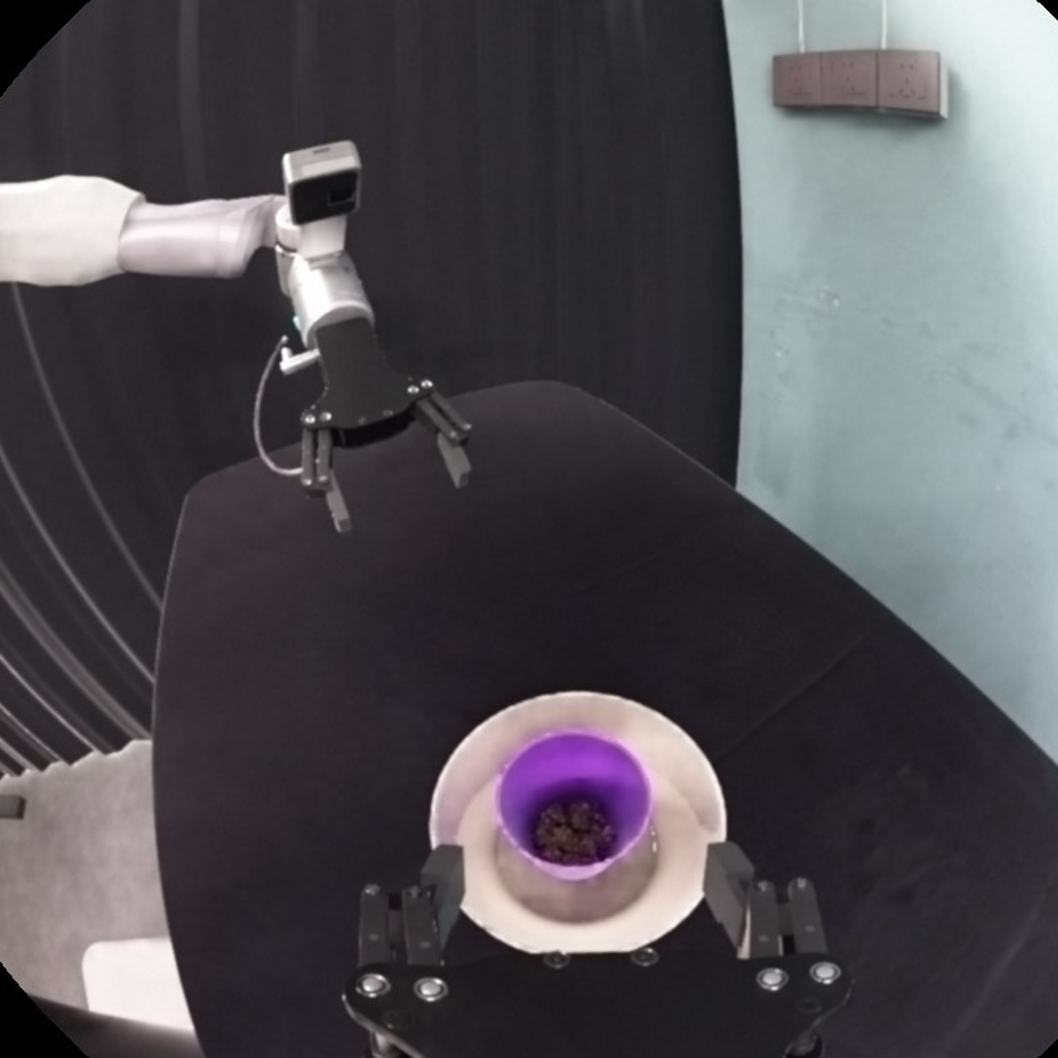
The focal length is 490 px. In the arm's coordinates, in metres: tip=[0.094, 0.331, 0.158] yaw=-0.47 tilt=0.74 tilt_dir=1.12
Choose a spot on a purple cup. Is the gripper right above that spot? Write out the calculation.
Purple cup: at (527, 792)
Going straight down, the gripper lands at: (580, 911)
Gap right in the picture ≈ -0.025 m
Gap up in the picture ≈ 0.054 m
Picture right, in the arm's axes = (cos(yaw), sin(yaw)) = (cos(-0.47), sin(-0.47)) = (0.892, -0.453)
Picture up, in the arm's axes = (-sin(yaw), cos(yaw)) = (0.453, 0.892)
Move = gap right * picture right + gap up * picture up = -0.025 * (0.892, -0.453) + 0.054 * (0.453, 0.892) = (0.002, 0.059) m
Goal = tip + move = (0.094, 0.331) + (0.002, 0.059) = (0.096, 0.390) m
Distance to move = sqrt(0.002^2 + 0.059^2) = 0.059 m
Lined up (within 0.02 m)? 0.059 >= 0.02, so no
